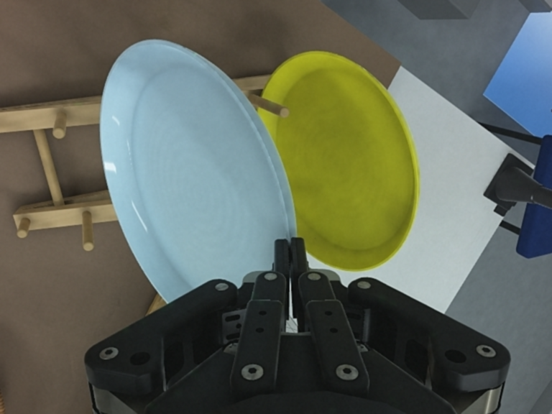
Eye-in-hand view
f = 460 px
Please say whether the wooden plate rack at x=20, y=117 lies to the right of the robot's hand. Nope.
Find the distance between the wooden plate rack at x=20, y=117 and the camera. Tell me briefly. Estimated at 40.4 cm.
